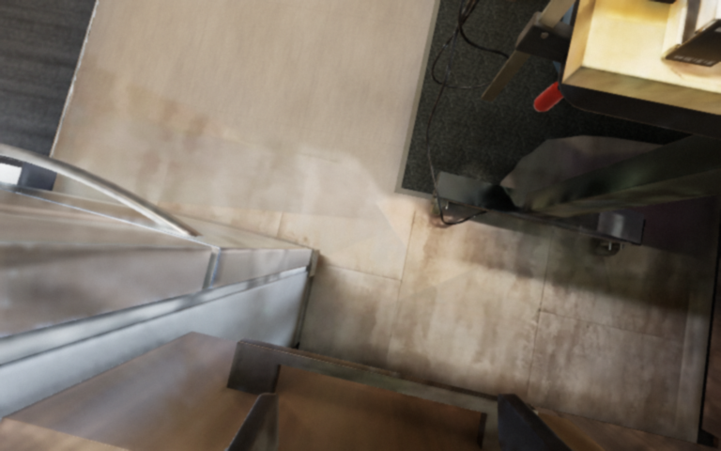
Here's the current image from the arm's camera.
left/right + up/down from the gripper axis to the surface at (19, 288)
Report lengths in cm. Left: 19.4 cm / up: 4.3 cm
How should the jaws travel relative to themselves to get to the surface at (713, 90)? Report lengths in cm. Right: 28.1 cm / up: 19.1 cm / forward: 10.0 cm
would 8 cm of forward travel leave the gripper short of the surface at (75, 264) No
